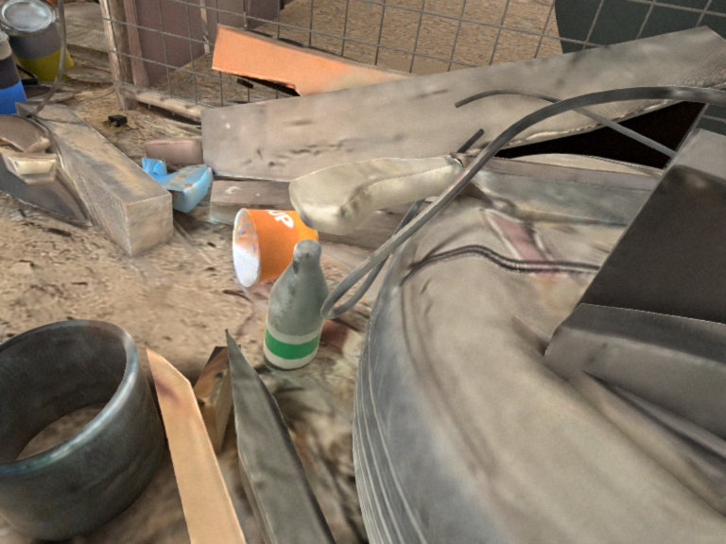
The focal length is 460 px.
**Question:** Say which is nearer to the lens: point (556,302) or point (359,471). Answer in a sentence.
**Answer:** In this photo, of point (556,302) and point (359,471), the one closer to the camera is point (556,302).

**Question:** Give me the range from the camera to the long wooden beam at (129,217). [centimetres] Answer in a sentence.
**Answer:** From where the picture was taken, the long wooden beam at (129,217) is about 53.4 cm away.

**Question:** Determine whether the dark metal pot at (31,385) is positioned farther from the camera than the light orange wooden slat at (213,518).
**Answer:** Yes

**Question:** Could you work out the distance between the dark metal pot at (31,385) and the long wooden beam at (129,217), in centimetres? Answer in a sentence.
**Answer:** The distance from the dark metal pot at (31,385) to the long wooden beam at (129,217) is 22.6 cm.

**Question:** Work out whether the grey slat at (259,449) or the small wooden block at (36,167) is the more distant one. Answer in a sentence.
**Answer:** Out of the grey slat at (259,449) and the small wooden block at (36,167), the one further from the camera is the small wooden block.

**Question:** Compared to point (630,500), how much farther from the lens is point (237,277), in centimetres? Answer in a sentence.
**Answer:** The distance from the camera to point (237,277) exceeds that to point (630,500) by 36.9 cm.

